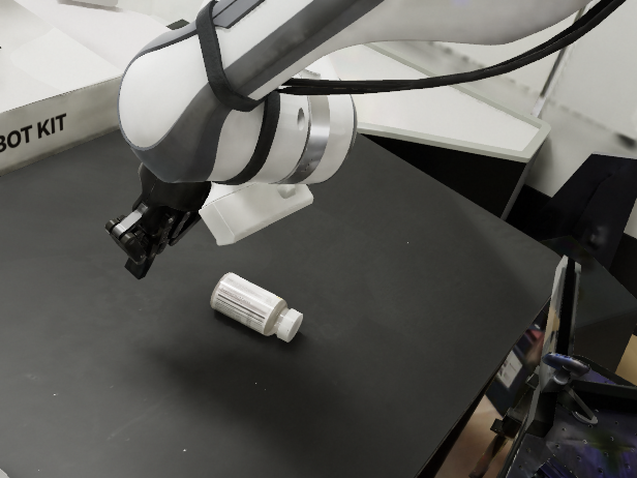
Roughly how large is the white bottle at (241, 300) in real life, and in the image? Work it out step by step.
True size ≈ 9.2 cm
Opposite edges: (215, 287), (282, 321)
Size in the image = √((282 − 215)² + (321 − 287)²) = 75 px
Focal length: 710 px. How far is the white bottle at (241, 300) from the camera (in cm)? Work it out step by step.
Depth = focal length × true size / size in the image = 710 × 9.2 / 75 = 87.1 cm
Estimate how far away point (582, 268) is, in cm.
186.7
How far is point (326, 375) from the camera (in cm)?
87.6
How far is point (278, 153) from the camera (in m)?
0.517
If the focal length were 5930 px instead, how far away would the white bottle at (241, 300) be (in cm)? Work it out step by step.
Depth = focal length × true size / size in the image = 5930 × 9.2 / 75 = 727.4 cm
